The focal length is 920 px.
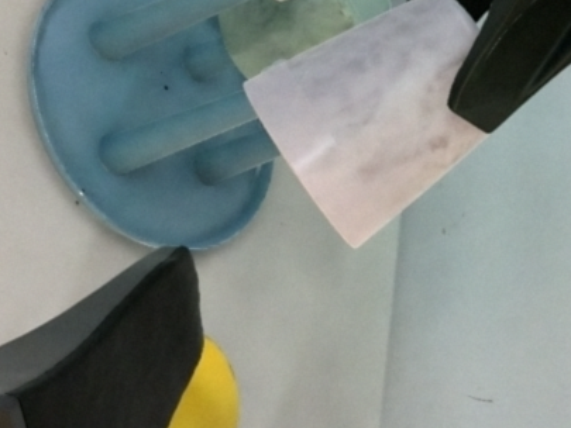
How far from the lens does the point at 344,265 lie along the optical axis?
2.269 feet

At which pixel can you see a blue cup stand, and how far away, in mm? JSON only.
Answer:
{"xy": [136, 164], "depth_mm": 538}

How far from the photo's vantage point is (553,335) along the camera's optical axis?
0.610m

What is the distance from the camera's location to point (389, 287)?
0.728 metres

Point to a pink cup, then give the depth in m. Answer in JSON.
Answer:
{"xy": [316, 103], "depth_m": 0.320}

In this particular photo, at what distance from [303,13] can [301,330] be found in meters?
0.225

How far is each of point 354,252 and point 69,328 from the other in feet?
1.835

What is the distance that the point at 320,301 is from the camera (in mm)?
662

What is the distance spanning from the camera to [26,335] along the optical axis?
150mm

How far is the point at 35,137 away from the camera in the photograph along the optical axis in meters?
0.521

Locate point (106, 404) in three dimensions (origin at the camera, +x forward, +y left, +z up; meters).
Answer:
(0.149, 0.027, -0.029)

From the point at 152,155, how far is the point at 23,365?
395 mm

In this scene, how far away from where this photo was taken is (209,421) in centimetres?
47.8

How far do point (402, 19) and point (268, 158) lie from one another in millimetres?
247

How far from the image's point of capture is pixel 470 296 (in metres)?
0.675

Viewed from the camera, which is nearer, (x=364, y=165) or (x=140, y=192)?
(x=364, y=165)

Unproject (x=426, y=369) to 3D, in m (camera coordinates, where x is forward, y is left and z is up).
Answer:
(0.674, -0.104, -0.115)

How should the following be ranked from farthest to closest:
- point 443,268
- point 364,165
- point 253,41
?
point 443,268
point 253,41
point 364,165
